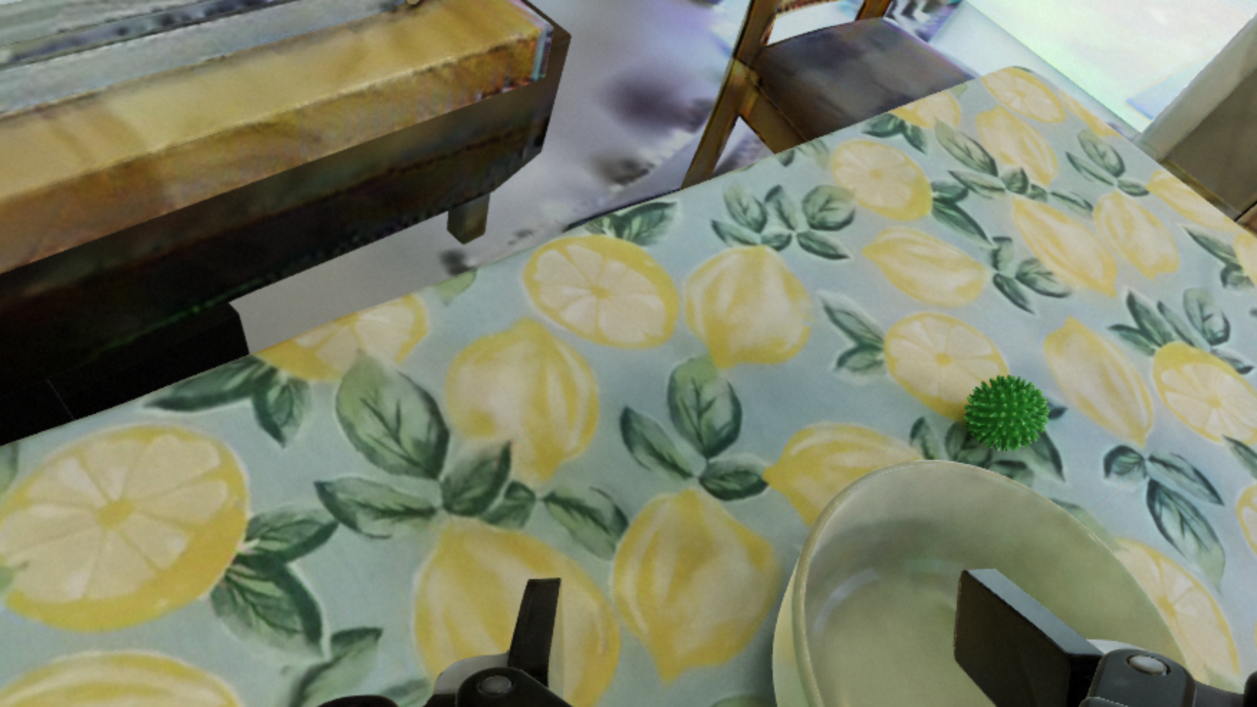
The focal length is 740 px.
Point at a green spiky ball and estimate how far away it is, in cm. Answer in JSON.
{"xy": [993, 407], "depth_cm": 35.5}
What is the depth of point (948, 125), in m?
0.54
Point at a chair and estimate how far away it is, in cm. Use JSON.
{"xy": [842, 63], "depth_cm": 112.1}
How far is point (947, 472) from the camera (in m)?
0.27
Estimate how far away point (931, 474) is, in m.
0.28
